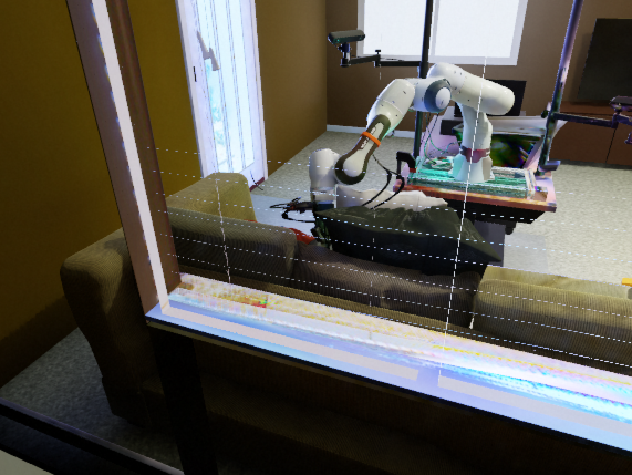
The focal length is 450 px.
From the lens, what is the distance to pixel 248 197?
6.994 feet

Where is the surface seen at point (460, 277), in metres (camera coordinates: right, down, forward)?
(0.388, 0.106, 1.220)

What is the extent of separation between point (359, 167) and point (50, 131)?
1403 millimetres

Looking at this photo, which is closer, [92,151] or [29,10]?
[29,10]

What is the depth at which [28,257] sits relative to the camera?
76.36 inches

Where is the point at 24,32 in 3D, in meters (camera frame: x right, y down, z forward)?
(-1.153, -0.812, 1.756)

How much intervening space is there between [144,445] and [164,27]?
82.69 inches

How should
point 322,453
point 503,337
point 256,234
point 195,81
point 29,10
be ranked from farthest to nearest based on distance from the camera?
point 195,81 → point 29,10 → point 322,453 → point 256,234 → point 503,337

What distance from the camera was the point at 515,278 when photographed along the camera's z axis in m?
1.84

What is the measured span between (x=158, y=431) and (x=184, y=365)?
714mm

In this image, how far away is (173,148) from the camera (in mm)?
2714

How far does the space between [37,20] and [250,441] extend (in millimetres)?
1817

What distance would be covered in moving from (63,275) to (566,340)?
4.678 ft

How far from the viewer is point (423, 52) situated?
2.00 metres

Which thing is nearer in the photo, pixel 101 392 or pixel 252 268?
pixel 252 268

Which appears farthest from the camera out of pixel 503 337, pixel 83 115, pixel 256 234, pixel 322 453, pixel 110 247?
pixel 83 115

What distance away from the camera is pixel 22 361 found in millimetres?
2002

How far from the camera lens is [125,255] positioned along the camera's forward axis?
1464 millimetres

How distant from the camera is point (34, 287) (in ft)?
6.54

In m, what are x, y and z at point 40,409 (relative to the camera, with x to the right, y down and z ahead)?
(-1.111, 0.691, 1.827)

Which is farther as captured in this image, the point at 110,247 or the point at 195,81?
the point at 195,81

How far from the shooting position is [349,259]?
130.7 cm

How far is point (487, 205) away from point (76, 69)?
189.2 centimetres
